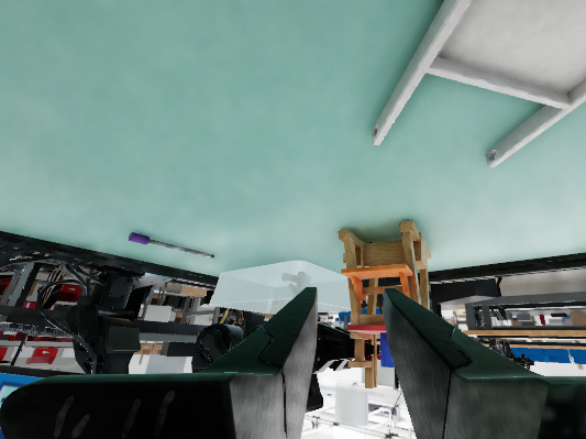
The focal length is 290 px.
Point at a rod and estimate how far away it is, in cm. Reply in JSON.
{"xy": [133, 238], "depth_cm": 39.3}
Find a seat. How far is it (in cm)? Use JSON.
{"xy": [365, 329], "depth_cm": 30.6}
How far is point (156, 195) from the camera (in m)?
0.29
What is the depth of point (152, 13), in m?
0.13
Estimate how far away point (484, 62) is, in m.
0.14
